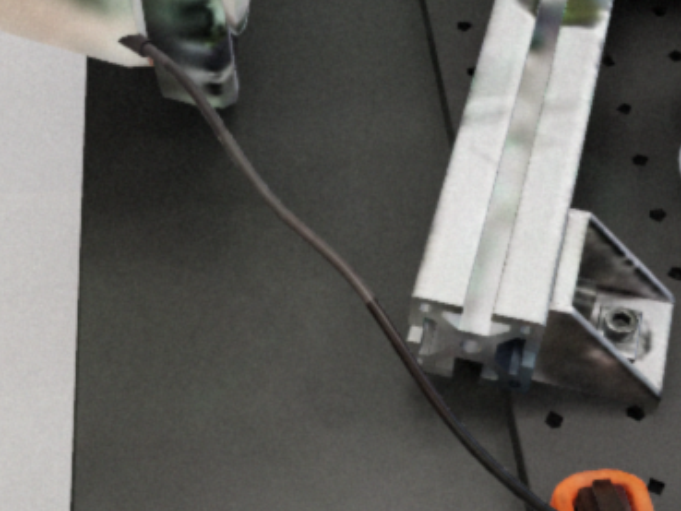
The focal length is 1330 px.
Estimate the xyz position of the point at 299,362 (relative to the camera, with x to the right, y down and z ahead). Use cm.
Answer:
(-1.4, 3.6, 44.3)

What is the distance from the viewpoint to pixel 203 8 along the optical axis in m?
0.424

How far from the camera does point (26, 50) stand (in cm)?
159.7

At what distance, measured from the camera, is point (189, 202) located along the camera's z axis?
48.4 centimetres

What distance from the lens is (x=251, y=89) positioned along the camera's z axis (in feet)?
1.698

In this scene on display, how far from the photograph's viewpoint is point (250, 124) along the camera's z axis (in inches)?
19.95

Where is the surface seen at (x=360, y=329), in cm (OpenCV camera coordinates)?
(0.7, 2.5, 45.1)

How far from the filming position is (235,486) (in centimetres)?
41.5

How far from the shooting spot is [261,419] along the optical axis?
43.0 cm

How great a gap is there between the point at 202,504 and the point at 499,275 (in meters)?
0.116

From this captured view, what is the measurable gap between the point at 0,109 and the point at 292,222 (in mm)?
1248

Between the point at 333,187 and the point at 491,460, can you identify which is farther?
the point at 333,187

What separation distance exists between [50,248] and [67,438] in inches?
9.28

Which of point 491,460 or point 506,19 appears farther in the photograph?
point 506,19

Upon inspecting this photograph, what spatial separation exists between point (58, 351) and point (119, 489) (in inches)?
37.54

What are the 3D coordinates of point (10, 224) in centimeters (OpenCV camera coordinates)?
(-36.1, -3.4, 143.8)

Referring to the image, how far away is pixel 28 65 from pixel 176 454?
4.065 ft

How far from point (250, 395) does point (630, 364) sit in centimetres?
12.0

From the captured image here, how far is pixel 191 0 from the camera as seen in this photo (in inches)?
16.60

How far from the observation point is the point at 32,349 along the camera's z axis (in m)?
1.343
